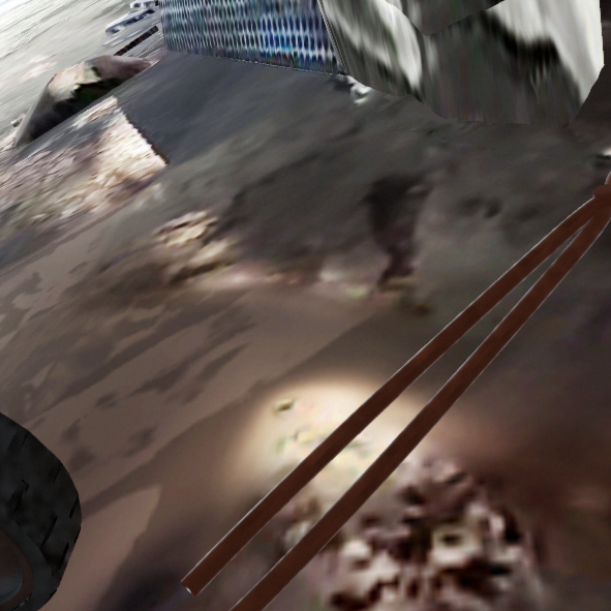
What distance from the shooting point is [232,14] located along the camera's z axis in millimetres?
1279

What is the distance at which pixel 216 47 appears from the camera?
1.393m

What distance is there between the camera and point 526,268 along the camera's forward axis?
450mm

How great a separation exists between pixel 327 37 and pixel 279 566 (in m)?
0.834

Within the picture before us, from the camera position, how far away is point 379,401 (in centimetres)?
39.7

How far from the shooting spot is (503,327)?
417 millimetres

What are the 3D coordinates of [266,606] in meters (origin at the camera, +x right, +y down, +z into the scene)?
(-0.019, 0.151, 0.326)

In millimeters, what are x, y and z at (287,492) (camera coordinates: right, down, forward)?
(-10, 104, 367)

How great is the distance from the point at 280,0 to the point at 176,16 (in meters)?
0.570

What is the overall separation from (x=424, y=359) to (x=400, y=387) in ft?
0.077

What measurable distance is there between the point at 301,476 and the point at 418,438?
0.222ft

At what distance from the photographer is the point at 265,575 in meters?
0.332

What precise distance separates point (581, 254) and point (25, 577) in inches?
15.04

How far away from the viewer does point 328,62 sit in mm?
1013

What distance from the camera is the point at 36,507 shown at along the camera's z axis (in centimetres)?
30.1

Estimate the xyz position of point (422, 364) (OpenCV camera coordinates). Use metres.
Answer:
(0.070, 0.037, 0.412)

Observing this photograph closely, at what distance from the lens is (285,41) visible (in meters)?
1.115
